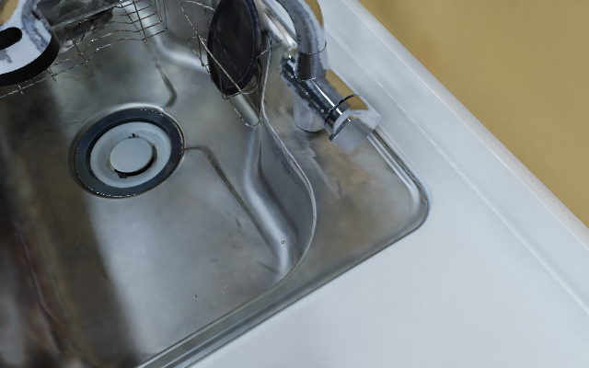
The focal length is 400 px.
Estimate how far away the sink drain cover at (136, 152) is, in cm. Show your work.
Physical span ≈ 14.3 cm
Edges: (90, 164), (171, 144)
Apparent span = √((171 - 90)² + (164 - 144)²) = 83 px
Depth = focal length × physical span / apparent span = 400 × 14.3 / 83 = 68.9 cm
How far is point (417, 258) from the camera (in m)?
0.41
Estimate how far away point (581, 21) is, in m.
0.29
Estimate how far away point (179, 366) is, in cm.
35.8
